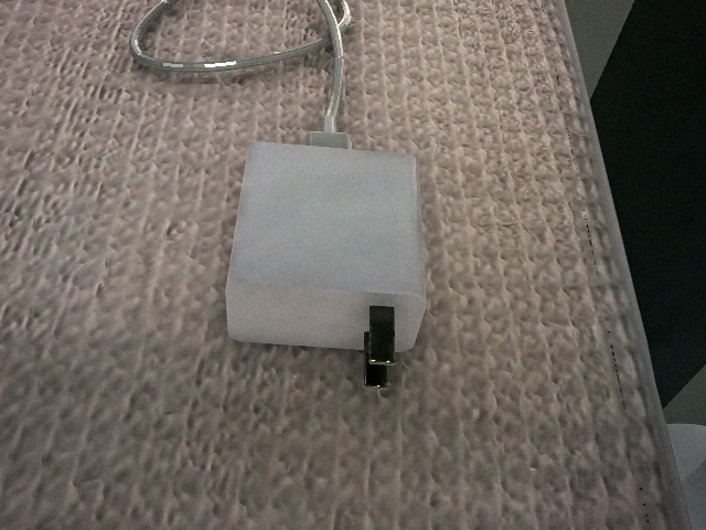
> how far away is the cable at (342, 27) from the white charger block at (333, 285)
A) 50.0 centimetres B) 94.6 centimetres C) 26.4 centimetres D) 14.0 centimetres
D) 14.0 centimetres
> how far away is the surface at (359, 151) from the surface at (671, 87)
A) 15.6 centimetres B) 32.6 centimetres C) 7.5 centimetres D) 67.8 centimetres
B) 32.6 centimetres
> how far away is the surface at (697, 221) from the surface at (594, 85)
A) 112.7 centimetres B) 167.7 centimetres C) 249.5 centimetres D) 371.3 centimetres
A) 112.7 centimetres
> how far away is the surface at (268, 337) from the surface at (690, 212)
A) 8.6 centimetres B) 18.3 centimetres C) 83.8 centimetres D) 39.2 centimetres
D) 39.2 centimetres
> Is the white charger block at (333, 285) farther from the camera than the surface at (690, 212), or is it the other way around?
A) the surface at (690, 212) B) the white charger block at (333, 285)
A) the surface at (690, 212)
> which one is more distant the surface at (359, 151) or the surface at (594, 85)
A) the surface at (594, 85) B) the surface at (359, 151)
A) the surface at (594, 85)
